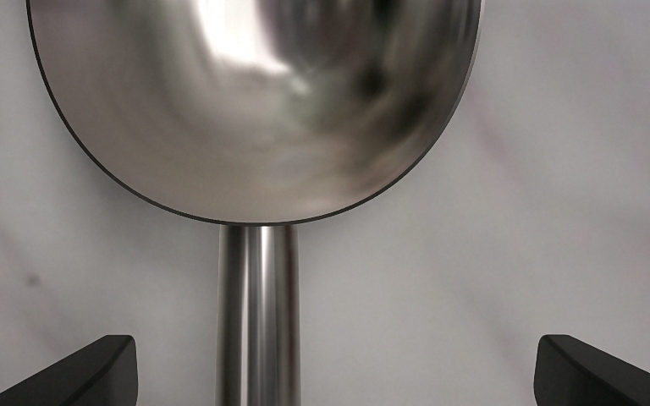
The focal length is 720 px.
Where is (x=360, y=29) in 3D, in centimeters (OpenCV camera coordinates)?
(1.0, -4.7, 19.5)

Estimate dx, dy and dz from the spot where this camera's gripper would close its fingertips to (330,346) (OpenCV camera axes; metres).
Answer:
(0.000, 0.018, 0.106)

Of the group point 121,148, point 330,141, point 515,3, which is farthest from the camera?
point 515,3

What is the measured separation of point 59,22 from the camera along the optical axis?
163 millimetres

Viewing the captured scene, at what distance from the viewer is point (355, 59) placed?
0.642 feet

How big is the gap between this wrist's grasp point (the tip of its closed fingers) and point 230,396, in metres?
0.044

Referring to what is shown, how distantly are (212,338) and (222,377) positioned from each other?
0.064 metres

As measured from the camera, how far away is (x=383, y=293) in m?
0.217

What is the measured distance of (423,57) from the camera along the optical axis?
18.0 centimetres

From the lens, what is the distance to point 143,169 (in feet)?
0.540

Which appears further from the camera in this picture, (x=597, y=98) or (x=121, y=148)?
(x=597, y=98)

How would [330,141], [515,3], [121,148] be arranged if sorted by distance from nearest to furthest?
[121,148]
[330,141]
[515,3]

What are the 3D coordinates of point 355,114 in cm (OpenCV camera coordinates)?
(0.8, -2.3, 19.1)

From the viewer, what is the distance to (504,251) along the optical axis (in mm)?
221

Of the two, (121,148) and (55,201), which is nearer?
(121,148)

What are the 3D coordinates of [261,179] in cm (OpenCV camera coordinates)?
(-1.6, -0.6, 18.0)

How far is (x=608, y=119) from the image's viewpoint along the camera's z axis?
0.220 metres

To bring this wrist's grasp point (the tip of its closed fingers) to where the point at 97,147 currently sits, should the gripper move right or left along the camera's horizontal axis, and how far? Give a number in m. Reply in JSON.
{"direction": "left", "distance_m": 0.051}

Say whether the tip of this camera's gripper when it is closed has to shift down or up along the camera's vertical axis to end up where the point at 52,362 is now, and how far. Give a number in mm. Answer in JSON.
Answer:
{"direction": "down", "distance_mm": 20}

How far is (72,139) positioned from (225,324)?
0.081 m

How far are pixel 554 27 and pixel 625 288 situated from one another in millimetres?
85

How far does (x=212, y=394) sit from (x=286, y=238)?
8.4 centimetres

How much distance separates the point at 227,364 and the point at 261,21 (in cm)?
9.8

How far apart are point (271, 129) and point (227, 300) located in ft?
0.201

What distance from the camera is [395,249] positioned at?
0.708 feet

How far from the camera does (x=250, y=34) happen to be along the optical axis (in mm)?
199
